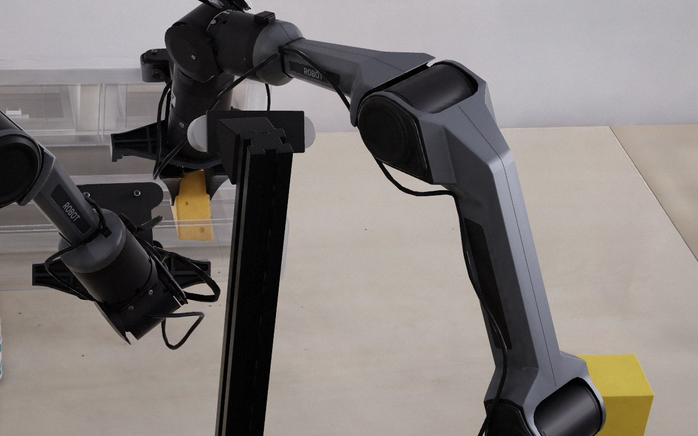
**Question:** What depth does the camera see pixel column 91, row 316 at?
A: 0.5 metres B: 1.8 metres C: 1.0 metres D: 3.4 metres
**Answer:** B

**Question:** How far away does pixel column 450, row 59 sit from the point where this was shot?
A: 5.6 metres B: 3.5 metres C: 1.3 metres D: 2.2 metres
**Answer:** D

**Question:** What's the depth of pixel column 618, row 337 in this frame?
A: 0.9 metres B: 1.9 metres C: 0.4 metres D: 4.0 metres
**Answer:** B

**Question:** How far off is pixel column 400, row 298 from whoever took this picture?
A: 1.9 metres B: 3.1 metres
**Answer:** A

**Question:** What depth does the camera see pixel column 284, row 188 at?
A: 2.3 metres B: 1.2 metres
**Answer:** B

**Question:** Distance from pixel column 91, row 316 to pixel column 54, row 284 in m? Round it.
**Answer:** 0.2 metres

